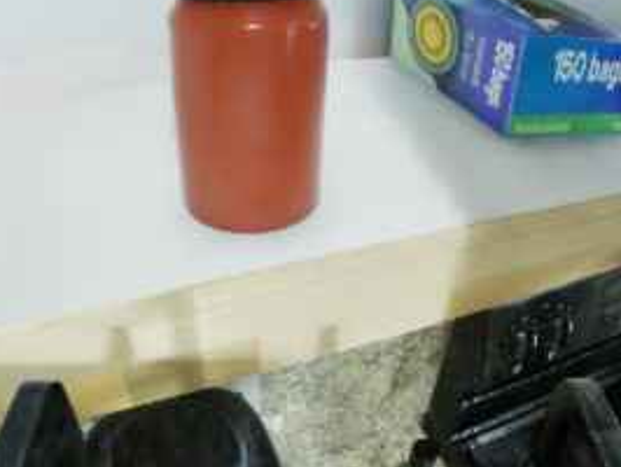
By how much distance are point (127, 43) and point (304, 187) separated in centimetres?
25.6

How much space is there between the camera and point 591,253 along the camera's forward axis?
0.343 metres

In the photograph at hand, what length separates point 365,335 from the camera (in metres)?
0.293

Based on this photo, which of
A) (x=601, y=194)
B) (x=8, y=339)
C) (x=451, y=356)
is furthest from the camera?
(x=451, y=356)

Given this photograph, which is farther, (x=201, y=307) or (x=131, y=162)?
(x=131, y=162)

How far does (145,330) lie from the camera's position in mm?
233

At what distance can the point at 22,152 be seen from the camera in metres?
0.338

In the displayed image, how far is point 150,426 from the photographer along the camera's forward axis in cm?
53.7

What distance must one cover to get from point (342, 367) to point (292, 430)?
13.8 cm

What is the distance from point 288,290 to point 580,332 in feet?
2.353

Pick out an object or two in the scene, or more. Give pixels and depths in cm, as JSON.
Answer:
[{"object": "blue box", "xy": [545, 54], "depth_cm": 34.1}]

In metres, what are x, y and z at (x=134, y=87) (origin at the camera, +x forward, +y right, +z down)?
(0.436, -0.144, -0.123)

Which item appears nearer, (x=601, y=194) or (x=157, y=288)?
(x=157, y=288)

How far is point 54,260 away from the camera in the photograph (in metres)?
0.242

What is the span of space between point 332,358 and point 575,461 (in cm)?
67.9

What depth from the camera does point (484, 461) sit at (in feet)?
2.708

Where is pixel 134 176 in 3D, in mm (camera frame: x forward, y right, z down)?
(308, -101, -34)

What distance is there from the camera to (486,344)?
0.723m
